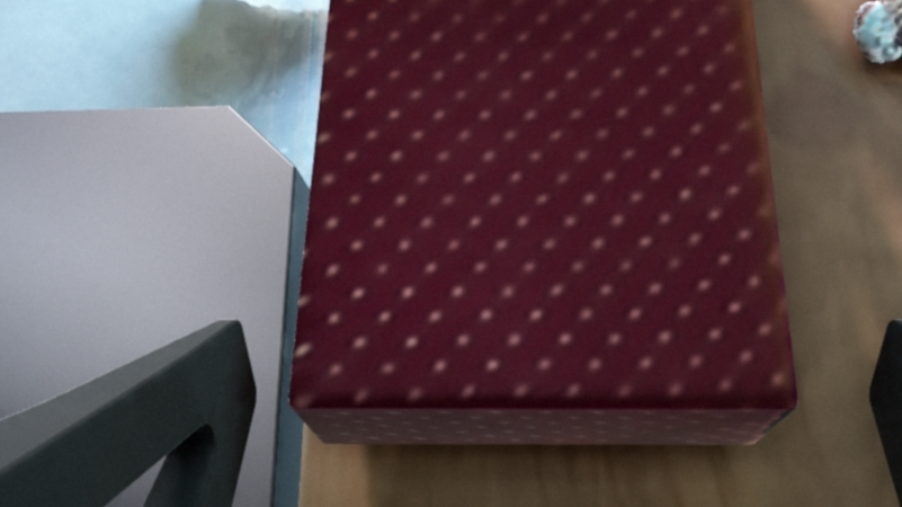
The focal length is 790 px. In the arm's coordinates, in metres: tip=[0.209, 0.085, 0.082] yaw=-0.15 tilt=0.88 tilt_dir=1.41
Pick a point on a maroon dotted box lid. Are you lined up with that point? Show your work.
Maroon dotted box lid: pixel (463, 83)
Where the gripper would land, going straight down: (555, 390)
Offset right in the picture ≈ -0.014 m
Offset up in the picture ≈ 0.039 m
Picture right, in the arm's axes = (cos(yaw), sin(yaw)) = (cos(-0.15), sin(-0.15)) = (0.989, -0.149)
Picture up, in the arm's axes = (-sin(yaw), cos(yaw)) = (0.149, 0.989)
Move = offset right · picture right + offset up · picture up = -0.014 · (0.989, -0.149) + 0.039 · (0.149, 0.989) = (-0.008, 0.041) m
Target = tip + move = (0.209, 0.085) + (-0.008, 0.041) = (0.201, 0.126) m
Distance to move = √((-0.008)² + 0.041²) = 0.042 m
Lined up (within 0.02 m)? 0.042 ≥ 0.02, so no
